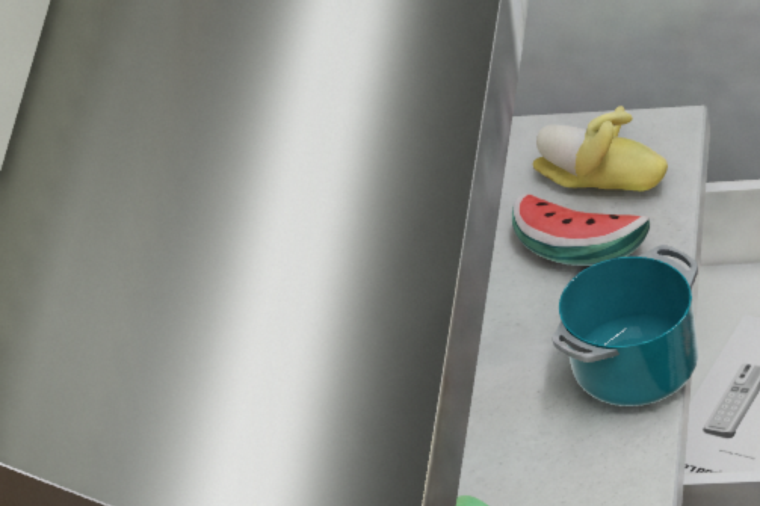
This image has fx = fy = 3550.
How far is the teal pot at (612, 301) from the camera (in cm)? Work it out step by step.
True size ≈ 13.2 cm
Edge pixels: (624, 256), (624, 406)
Size in pixels = 406 − 256 = 150 px
Distance = focal length × true size / size in pixels = 3550 × 13.2 / 150 = 312.4 cm
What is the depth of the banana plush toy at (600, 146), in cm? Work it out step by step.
True size ≈ 10.8 cm
Edge pixels: (536, 143), (652, 150)
Size in pixels = √((652 − 536)² + (150 − 143)²) = 116 px
Distance = focal length × true size / size in pixels = 3550 × 10.8 / 116 = 330.5 cm
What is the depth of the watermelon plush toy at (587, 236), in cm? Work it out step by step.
True size ≈ 12.0 cm
Edge pixels: (512, 222), (638, 246)
Size in pixels = √((638 − 512)² + (246 − 222)²) = 128 px
Distance = focal length × true size / size in pixels = 3550 × 12.0 / 128 = 332.8 cm
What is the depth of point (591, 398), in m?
3.031
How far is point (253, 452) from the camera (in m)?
2.035
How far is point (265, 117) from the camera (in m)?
2.224
